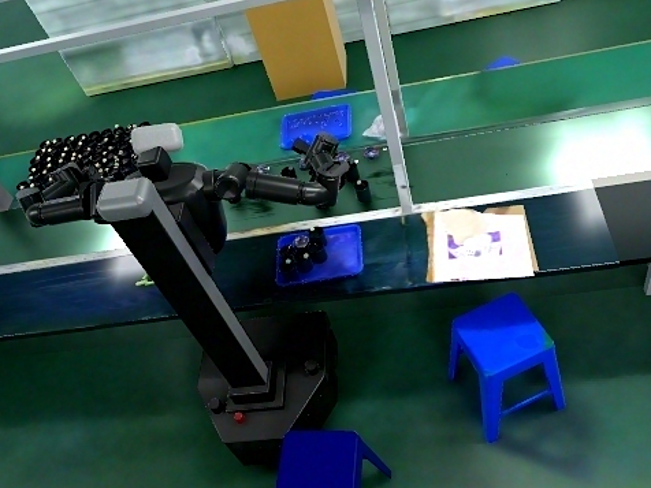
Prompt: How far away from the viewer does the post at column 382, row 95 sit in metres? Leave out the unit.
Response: 2.05

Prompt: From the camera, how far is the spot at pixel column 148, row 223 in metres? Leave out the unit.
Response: 1.82

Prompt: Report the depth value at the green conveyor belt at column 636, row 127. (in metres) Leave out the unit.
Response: 2.47

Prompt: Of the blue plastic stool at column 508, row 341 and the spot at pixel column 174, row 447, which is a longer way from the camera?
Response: spot at pixel column 174, row 447

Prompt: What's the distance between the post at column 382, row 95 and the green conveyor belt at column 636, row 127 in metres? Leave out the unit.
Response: 1.12

